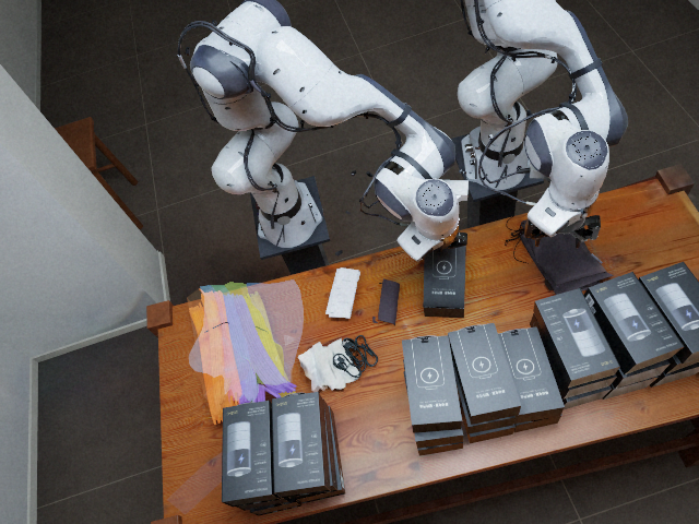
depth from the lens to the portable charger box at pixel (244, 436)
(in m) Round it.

1.2 m

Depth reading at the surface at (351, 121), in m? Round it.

2.8 m

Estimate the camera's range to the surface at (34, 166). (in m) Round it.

1.7 m

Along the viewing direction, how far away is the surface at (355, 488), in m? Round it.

1.3 m

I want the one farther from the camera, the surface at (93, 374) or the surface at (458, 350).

the surface at (93, 374)

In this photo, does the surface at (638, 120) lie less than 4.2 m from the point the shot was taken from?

yes

